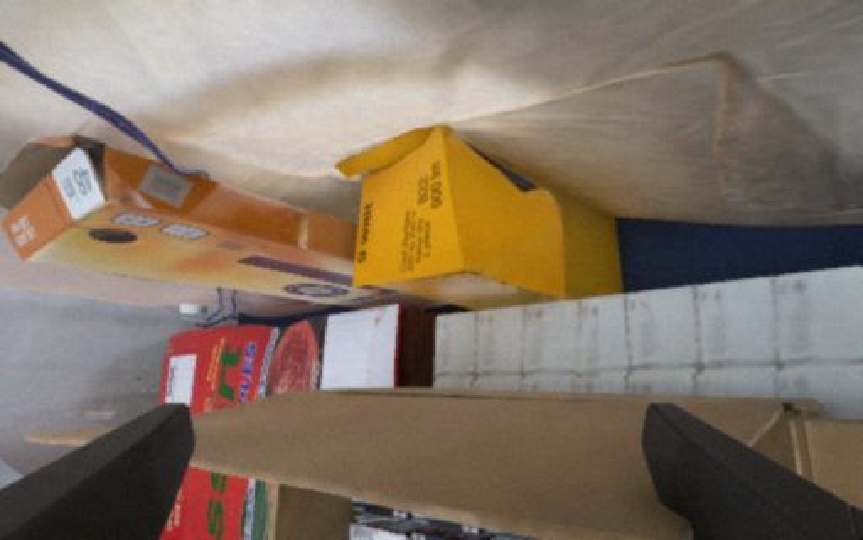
what's the side-to-side gap from the fingers to the yellow box seen at <460, 213> -> 2.0 centimetres to the right
I want to know the distance between the gripper fingertips and the blue cable. -> 19.2 centimetres
Looking at the gripper, is the point at <653, 302> off to its left or its right? -> Right
